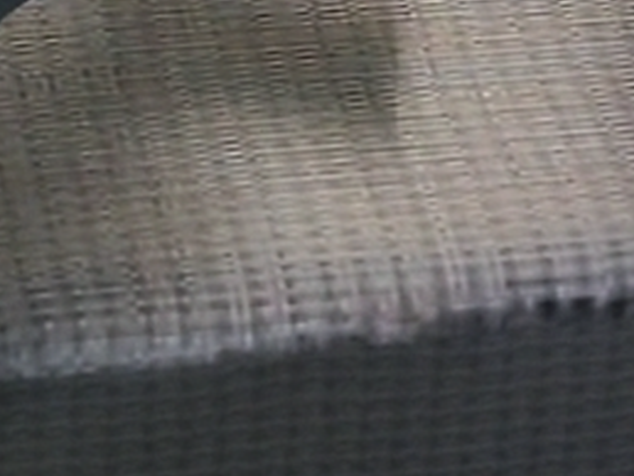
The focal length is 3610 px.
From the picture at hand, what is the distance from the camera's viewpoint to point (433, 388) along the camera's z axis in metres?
1.12

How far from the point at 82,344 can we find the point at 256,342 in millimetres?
53

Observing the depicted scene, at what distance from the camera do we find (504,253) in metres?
1.11

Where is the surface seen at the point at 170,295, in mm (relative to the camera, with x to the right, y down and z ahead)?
(-44, 17, 1091)

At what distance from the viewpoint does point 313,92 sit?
3.864ft

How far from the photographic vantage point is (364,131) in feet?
3.81

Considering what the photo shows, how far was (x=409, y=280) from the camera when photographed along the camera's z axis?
1.10 metres

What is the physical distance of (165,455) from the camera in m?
1.11

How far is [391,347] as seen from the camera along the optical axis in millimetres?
1104

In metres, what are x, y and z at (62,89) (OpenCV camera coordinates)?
(-0.083, -0.048, 1.172)

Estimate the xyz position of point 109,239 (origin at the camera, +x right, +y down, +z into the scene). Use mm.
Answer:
(-64, 0, 1110)

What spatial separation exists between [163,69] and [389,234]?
112 mm

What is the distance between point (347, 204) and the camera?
1.13 meters

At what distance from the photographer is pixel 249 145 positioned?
1.15m

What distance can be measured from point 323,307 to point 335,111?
0.316ft
